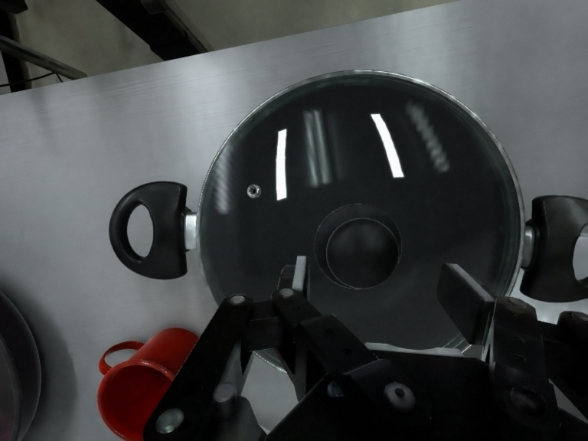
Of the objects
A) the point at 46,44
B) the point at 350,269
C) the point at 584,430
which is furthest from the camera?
the point at 46,44

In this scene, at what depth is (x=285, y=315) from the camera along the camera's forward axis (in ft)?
0.332

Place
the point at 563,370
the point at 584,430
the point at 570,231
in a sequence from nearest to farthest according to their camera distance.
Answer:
the point at 584,430
the point at 563,370
the point at 570,231

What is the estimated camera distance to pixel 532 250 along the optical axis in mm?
222

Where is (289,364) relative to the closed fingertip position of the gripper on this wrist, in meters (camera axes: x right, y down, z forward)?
(-0.045, 0.025, -0.059)

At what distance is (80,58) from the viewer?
1.233 meters

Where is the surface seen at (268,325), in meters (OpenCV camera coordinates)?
(-0.010, 0.039, 0.108)

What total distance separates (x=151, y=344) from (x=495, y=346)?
332 mm

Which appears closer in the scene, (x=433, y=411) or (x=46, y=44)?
(x=433, y=411)

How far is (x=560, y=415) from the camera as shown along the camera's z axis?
7.0cm

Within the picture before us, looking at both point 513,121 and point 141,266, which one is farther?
point 513,121

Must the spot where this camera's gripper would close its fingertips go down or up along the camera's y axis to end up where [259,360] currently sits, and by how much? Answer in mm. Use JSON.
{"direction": "down", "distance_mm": 144}

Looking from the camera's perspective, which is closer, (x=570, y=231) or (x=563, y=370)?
(x=563, y=370)

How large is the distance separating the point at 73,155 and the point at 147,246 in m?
0.136

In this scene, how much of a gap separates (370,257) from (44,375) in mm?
463

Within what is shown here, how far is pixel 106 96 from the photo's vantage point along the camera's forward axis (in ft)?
1.081

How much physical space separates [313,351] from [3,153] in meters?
0.455

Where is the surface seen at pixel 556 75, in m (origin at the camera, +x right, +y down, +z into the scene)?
(0.269, -0.148, 0.296)

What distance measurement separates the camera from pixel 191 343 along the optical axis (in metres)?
0.335

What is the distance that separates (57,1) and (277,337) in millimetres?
1761

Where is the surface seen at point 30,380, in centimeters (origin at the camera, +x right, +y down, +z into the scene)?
(-30.8, 18.6, 33.7)

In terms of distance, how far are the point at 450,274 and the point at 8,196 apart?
1.564 feet

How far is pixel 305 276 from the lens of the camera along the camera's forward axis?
0.431 ft

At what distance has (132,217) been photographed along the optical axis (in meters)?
0.345

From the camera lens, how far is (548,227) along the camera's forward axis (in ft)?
0.703

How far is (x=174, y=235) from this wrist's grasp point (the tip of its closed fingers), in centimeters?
15.7

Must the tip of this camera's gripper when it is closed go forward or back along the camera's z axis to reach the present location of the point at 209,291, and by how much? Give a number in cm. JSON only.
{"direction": "forward", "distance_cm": 6.8}
